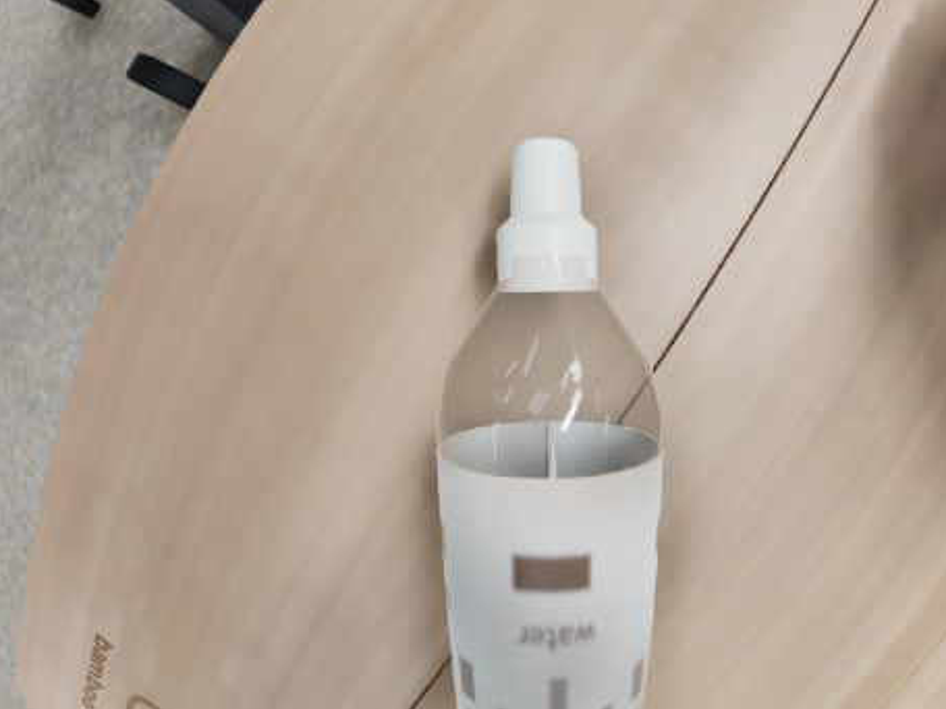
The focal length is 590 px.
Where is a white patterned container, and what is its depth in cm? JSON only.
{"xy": [546, 564], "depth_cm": 10.6}
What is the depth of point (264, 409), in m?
0.151
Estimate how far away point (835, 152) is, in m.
0.138
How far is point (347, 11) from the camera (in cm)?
13.2
